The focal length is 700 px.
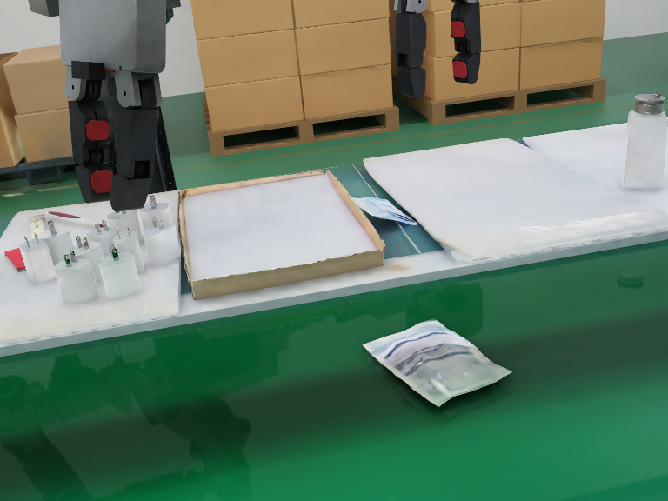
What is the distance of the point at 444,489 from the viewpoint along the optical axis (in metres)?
0.561

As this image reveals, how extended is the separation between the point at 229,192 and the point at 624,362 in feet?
2.249

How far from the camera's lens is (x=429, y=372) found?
2.217ft

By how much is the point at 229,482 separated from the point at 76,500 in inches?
5.05

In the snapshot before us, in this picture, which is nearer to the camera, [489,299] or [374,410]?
[374,410]

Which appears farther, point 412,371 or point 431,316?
point 431,316

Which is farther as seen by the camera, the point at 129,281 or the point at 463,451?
the point at 129,281

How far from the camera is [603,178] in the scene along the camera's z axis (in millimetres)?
1090

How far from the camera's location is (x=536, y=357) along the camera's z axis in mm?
713

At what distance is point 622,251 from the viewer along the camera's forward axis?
90.4 centimetres

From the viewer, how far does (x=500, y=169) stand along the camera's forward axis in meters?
1.155

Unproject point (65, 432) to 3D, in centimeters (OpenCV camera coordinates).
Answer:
(-25.6, 17.4, 66.8)

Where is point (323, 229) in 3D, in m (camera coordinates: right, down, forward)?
(-0.014, -0.030, 0.986)

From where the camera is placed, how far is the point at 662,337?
2.379 ft

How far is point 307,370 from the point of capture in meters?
0.725

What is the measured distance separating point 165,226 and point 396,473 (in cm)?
49.5

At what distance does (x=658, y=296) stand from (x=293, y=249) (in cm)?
44.9
